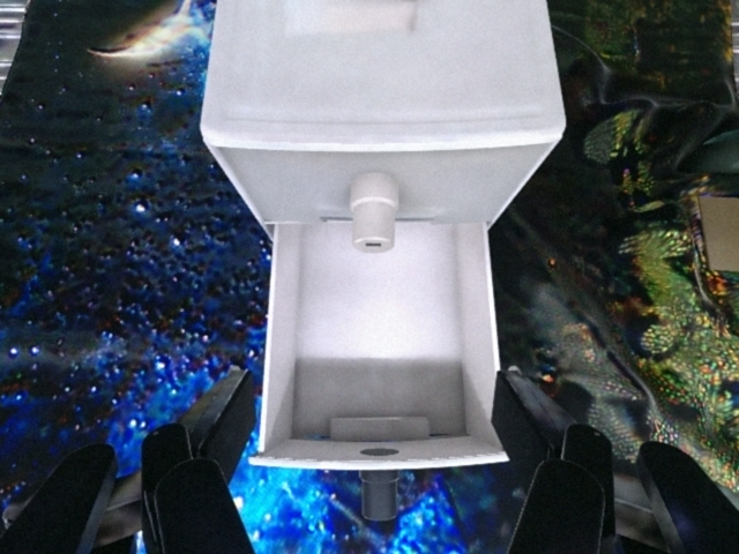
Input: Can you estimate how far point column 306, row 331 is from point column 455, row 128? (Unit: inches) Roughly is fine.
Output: around 9 in
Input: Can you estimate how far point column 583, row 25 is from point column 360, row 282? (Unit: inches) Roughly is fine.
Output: around 16 in
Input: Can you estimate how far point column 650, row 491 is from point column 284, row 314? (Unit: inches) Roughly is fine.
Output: around 10 in
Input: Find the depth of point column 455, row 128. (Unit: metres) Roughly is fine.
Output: around 0.17 m
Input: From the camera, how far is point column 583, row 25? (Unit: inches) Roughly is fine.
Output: around 17 in
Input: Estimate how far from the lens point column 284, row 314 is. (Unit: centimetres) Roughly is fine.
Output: around 29 cm
